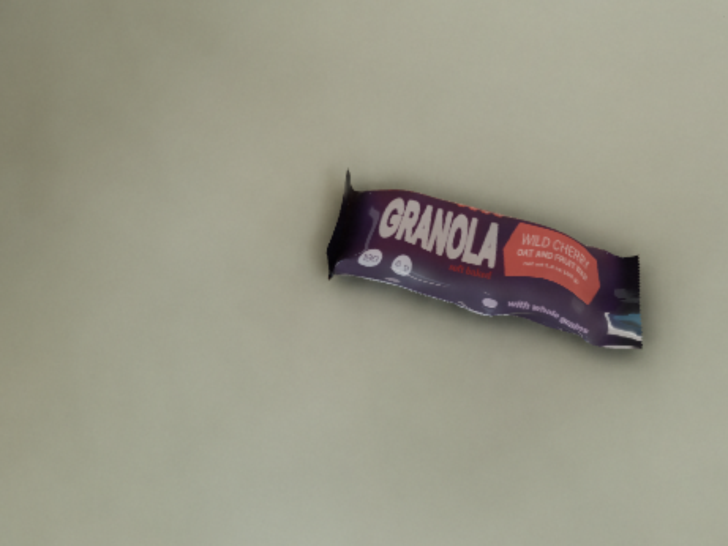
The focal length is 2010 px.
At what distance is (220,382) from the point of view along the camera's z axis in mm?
861

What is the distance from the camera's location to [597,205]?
885 millimetres

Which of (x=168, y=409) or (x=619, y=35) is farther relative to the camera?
(x=619, y=35)

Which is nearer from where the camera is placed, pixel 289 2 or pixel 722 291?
pixel 722 291

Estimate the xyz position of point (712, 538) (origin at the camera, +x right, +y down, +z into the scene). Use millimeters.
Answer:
(142, 108, 817)

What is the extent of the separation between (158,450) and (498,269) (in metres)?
0.162

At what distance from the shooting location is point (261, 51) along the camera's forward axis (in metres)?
0.930

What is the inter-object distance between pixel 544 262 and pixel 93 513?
21.6 centimetres

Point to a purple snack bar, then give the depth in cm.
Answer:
(523, 258), 85.9 cm

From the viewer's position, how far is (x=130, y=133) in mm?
916

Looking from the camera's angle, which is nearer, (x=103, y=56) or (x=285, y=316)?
(x=285, y=316)

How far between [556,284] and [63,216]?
0.222 m

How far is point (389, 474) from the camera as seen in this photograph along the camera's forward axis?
2.750ft

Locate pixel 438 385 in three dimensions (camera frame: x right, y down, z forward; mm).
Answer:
(31, 48, 854)

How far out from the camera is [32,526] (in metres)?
0.839

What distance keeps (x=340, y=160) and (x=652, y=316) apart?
157 millimetres

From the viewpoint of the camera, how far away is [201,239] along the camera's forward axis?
89.1cm

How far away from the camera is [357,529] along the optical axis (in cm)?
82.9
